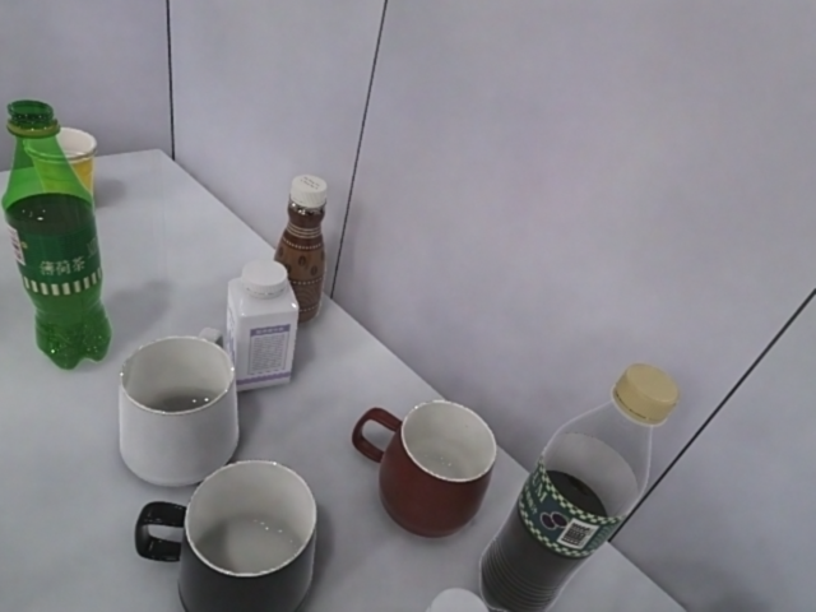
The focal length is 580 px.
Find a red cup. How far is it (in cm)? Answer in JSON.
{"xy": [431, 443], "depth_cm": 53.3}
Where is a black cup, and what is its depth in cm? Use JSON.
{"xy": [264, 527], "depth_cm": 45.4}
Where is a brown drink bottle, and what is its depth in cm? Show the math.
Location: (306, 237)
Endpoints: (275, 249), (325, 249)
Span in pixels = 325 - 275 = 50 px
True span ~ 5.1 cm
Distance from the camera = focal length * true span / span in pixels = 580 * 5.1 / 50 = 59.2 cm
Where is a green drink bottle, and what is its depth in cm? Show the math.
Location: (60, 246)
Endpoints: (21, 100), (86, 359)
Span in pixels = sqrt((86 - 21)**2 + (359 - 100)**2) = 267 px
True span ~ 22.1 cm
Distance from the camera = focal length * true span / span in pixels = 580 * 22.1 / 267 = 48.0 cm
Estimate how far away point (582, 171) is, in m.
0.427
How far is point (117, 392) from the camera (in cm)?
52.8
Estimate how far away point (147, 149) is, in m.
0.866
